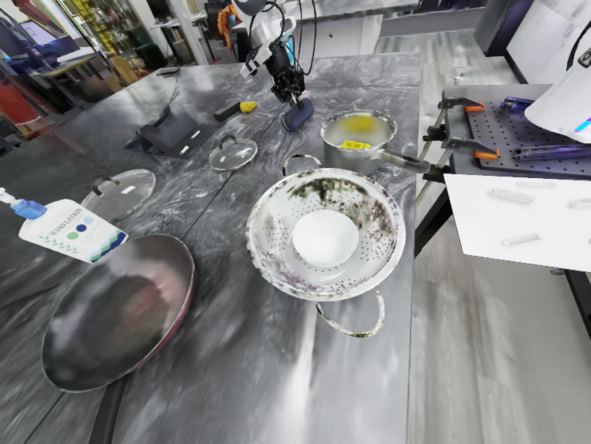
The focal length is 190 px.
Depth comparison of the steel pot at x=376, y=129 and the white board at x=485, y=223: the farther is the steel pot.
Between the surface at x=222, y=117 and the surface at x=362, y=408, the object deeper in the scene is the surface at x=222, y=117.
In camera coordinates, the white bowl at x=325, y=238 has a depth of 386 mm.
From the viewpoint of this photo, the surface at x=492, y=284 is 1232 mm away.
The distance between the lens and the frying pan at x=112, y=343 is 343 mm.
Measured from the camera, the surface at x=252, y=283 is 373 mm away.
